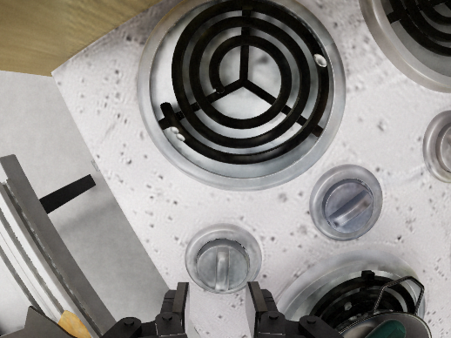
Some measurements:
Q: In this wrist-cam shot, is point (238, 202) right of the fingers?
A: Yes
Q: To grab point (329, 50), do I steer left or right?
A: Right
Q: What is the stove knob at (229, 260)'s position relative to the fingertips, in the tool frame? I need it in cm.
A: Right: 0.8 centimetres, up: 1.5 centimetres, forward: 2.5 centimetres
